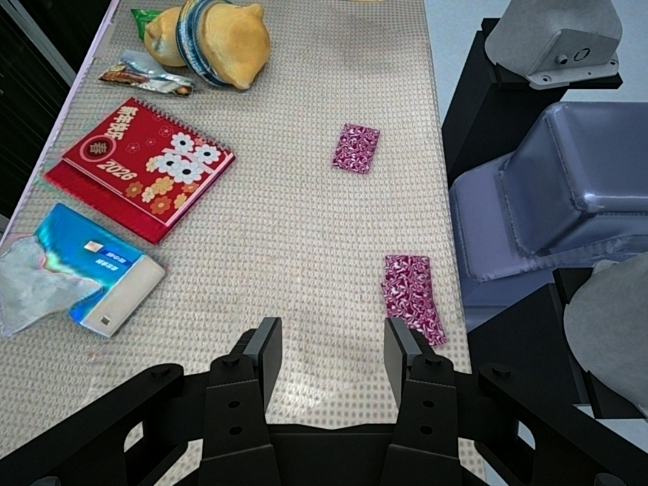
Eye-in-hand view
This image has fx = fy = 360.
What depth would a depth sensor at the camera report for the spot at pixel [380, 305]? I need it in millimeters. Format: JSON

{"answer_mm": 432}

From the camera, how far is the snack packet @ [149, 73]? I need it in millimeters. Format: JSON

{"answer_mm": 602}

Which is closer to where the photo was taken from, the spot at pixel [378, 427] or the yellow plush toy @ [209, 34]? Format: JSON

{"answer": "spot at pixel [378, 427]"}

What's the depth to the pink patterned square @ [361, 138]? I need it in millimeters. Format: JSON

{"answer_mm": 543}

